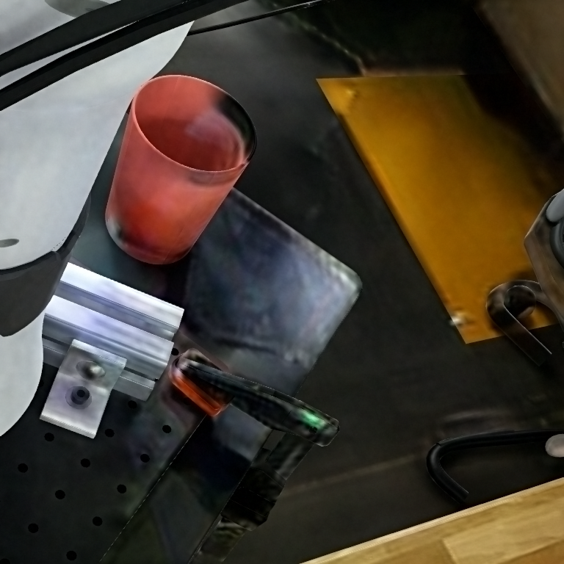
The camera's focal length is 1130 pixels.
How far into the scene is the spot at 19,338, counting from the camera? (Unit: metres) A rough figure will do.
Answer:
0.5 m
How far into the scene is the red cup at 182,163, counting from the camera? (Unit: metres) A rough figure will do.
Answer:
0.8 m
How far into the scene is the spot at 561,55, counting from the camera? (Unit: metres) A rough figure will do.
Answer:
2.4 m
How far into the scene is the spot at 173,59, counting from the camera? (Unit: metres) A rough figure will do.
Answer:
2.1 m
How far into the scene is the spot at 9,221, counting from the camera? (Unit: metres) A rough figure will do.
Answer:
0.4 m
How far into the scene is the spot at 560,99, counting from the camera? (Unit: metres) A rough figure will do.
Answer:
2.4 m
